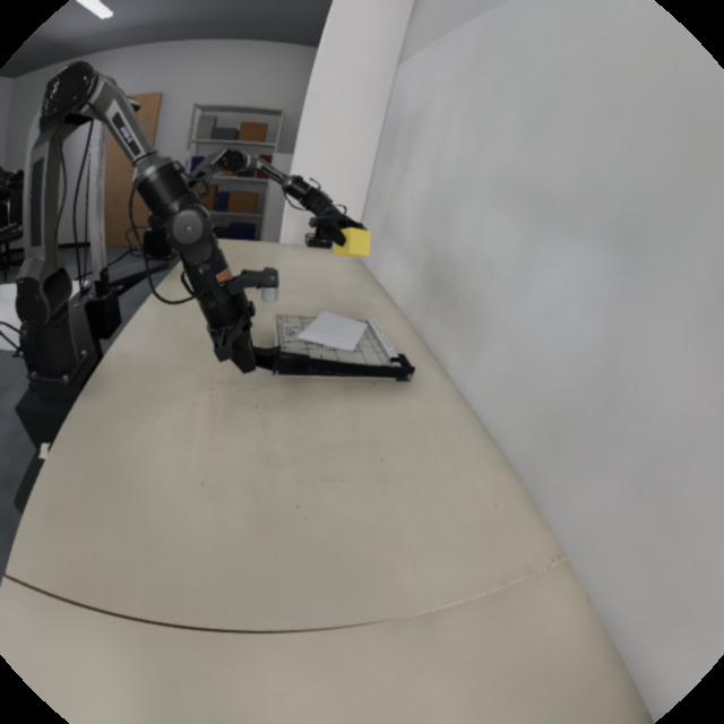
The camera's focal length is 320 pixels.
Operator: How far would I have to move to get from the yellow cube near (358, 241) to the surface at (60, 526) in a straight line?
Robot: I get 0.736 m.
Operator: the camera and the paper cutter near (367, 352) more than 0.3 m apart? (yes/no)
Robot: Yes.
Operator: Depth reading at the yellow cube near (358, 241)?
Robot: That's 0.689 m.
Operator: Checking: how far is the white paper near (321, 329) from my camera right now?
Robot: Depth: 0.623 m.
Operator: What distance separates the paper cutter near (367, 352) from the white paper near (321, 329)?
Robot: I'd say 0.104 m.
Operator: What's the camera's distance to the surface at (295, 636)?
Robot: 0.210 m or so.
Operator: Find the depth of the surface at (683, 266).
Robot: About 0.201 m from the camera.
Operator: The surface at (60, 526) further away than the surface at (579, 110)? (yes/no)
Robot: No.
